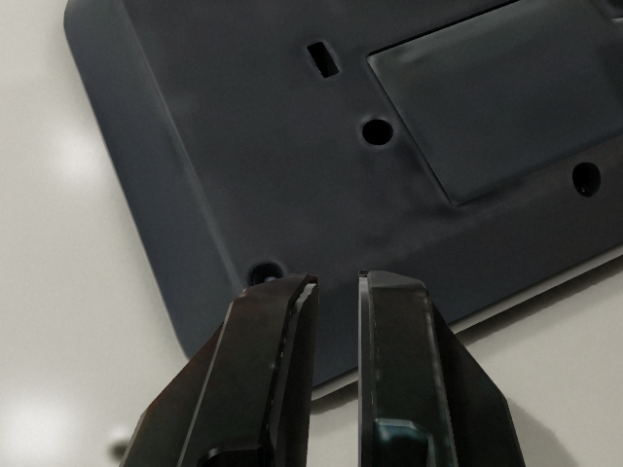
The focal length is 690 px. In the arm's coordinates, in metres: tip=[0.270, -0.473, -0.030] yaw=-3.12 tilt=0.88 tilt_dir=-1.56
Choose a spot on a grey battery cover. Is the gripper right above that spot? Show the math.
Grey battery cover: pixel (573, 88)
Going straight down, the gripper lands at: (349, 336)
Gap right in the picture ≈ 0.051 m
Gap up in the picture ≈ 0.058 m
Picture right, in the arm's axes = (cos(yaw), sin(yaw)) = (cos(-3.12), sin(-3.12)) = (-1.000, -0.022)
Picture up, in the arm's axes = (-sin(yaw), cos(yaw)) = (0.022, -1.000)
Move = gap right × picture right + gap up × picture up = 0.051 × (-1.000, -0.022) + 0.058 × (0.022, -1.000) = (-0.050, -0.059) m
Goal = tip + move = (0.270, -0.473) + (-0.050, -0.059) = (0.220, -0.532) m
Distance to move = √((-0.050)² + (-0.059)²) = 0.077 m
Lined up (within 0.02 m)? 0.077 ≥ 0.02, so no
